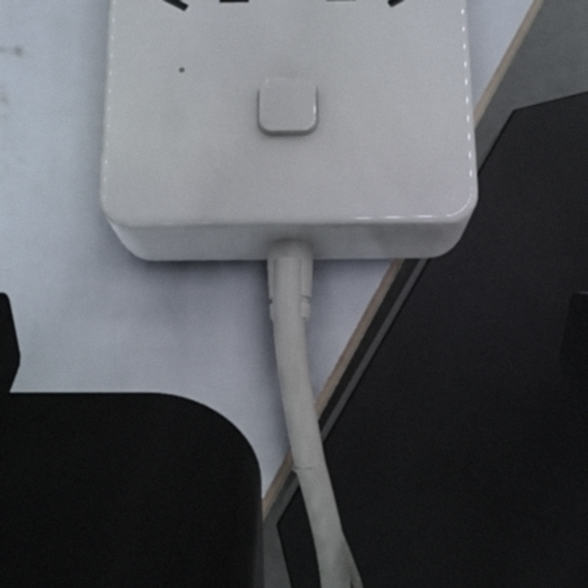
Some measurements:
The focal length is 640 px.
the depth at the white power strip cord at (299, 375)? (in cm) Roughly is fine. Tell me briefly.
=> About 15 cm.
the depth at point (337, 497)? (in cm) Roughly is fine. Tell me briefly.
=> About 61 cm.
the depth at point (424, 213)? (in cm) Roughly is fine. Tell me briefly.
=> About 14 cm.
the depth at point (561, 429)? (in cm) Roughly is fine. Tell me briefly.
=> About 61 cm.
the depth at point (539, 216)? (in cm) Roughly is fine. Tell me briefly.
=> About 65 cm.
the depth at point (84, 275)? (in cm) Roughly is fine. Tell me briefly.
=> About 17 cm.
